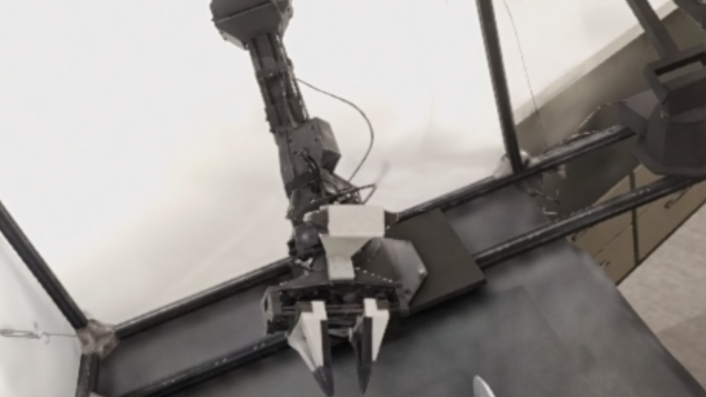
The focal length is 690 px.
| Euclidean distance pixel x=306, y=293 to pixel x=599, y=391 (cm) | 36.3 |
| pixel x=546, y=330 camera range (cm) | 87.5 |
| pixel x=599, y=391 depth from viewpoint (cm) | 77.5 |
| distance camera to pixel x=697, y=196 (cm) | 199.7 |
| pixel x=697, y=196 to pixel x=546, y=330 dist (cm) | 137.2 |
